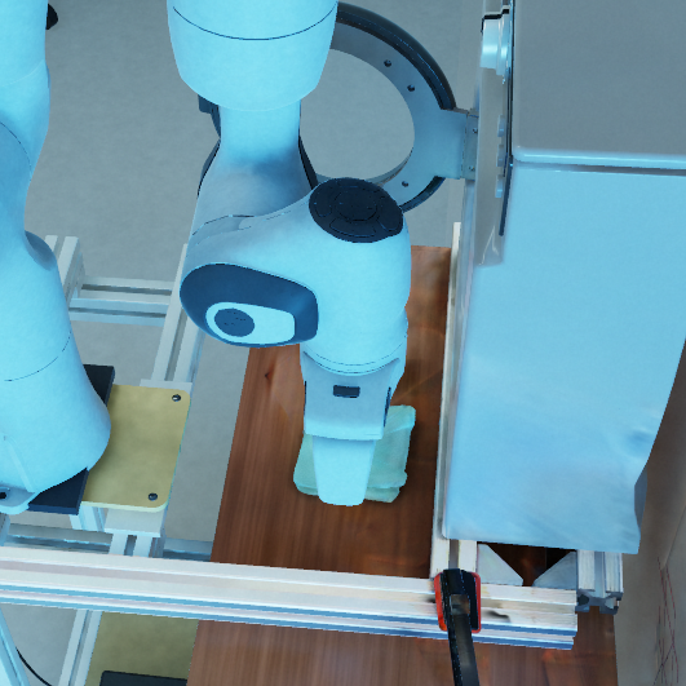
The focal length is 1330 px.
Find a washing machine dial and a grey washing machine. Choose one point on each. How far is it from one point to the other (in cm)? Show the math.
Washing machine dial: at (491, 36), depth ~ 96.9 cm
Grey washing machine: at (571, 151), depth ~ 82.5 cm
Offset in the image plane ~ 11.6 cm
Depth offset = 96.9 - 82.5 = 14.4 cm
Straight-line distance = sqrt(offset in the image plane**2 + depth offset**2) = sqrt(11.6**2 + 14.4**2) = 18.5 cm
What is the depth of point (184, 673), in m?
1.836
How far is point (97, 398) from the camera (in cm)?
124.3
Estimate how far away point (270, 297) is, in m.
0.997
